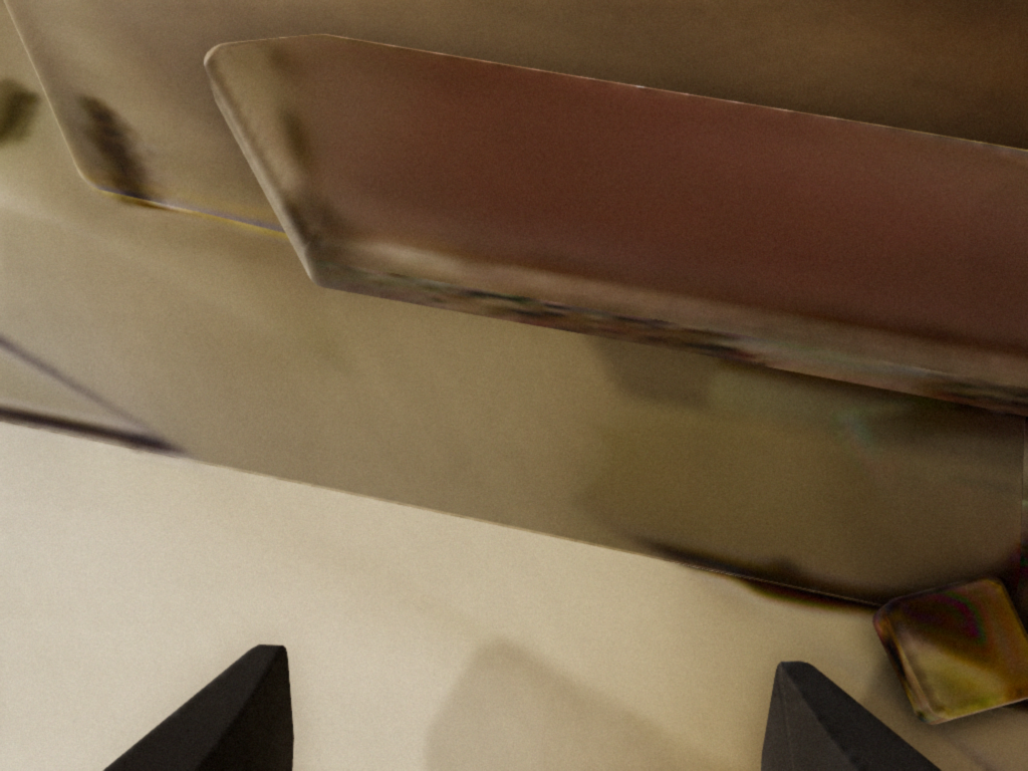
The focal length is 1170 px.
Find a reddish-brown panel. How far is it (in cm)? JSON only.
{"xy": [493, 165], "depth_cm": 10.1}
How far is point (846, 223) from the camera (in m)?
0.099
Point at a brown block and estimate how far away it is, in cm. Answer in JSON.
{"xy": [961, 658], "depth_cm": 13.7}
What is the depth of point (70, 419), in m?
0.157
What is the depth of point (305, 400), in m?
0.159
